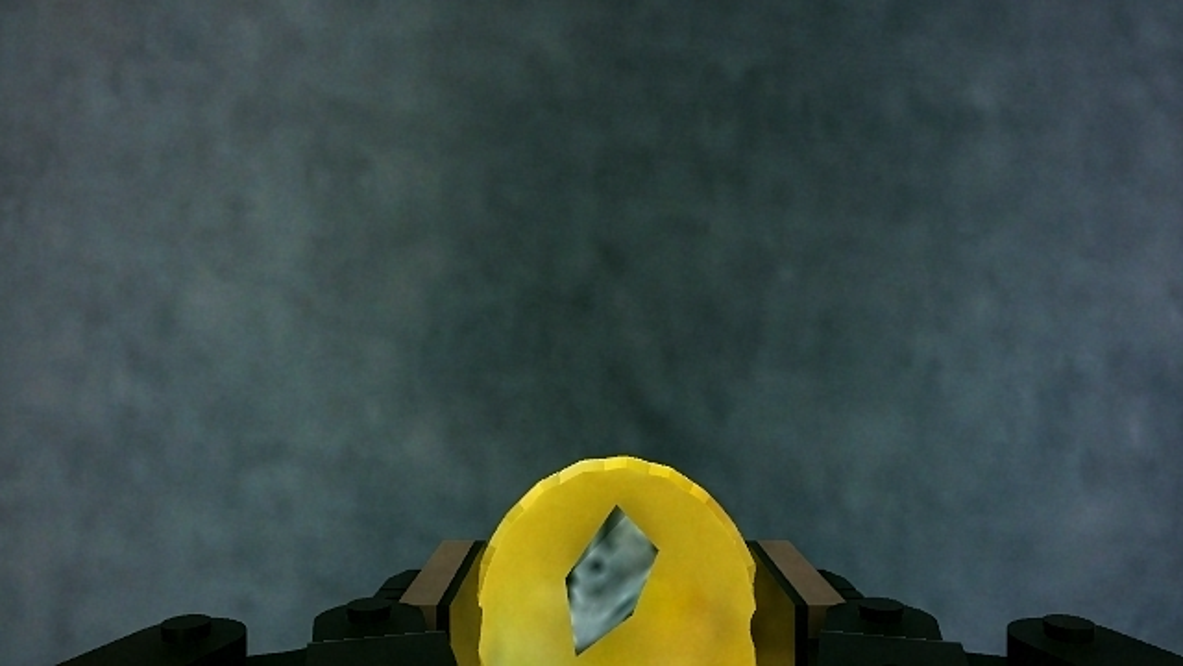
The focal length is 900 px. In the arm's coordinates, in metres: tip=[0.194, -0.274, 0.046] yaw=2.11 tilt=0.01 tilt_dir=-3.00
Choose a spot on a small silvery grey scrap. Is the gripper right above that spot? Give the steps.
Small silvery grey scrap: at (601, 600)
Going straight down, the gripper lands at: (613, 593)
Gap right in the picture ≈ -0.002 m
Gap up in the picture ≈ -0.001 m
Picture right, in the arm's axes = (cos(yaw), sin(yaw)) = (cos(2.11), sin(2.11)) = (-0.513, 0.858)
Picture up, in the arm's axes = (-sin(yaw), cos(yaw)) = (-0.858, -0.513)
Move = gap right · picture right + gap up · picture up = -0.002 · (-0.513, 0.858) + (-0.001) · (-0.858, -0.513) = (0.002, -0.001) m
Goal = tip + move = (0.194, -0.274) + (0.002, -0.001) = (0.196, -0.275) m
Length of the move = √(0.002² + (-0.001)²) = 0.002 m
Lined up (within 0.02 m)? 0.002 < 0.02, so yes
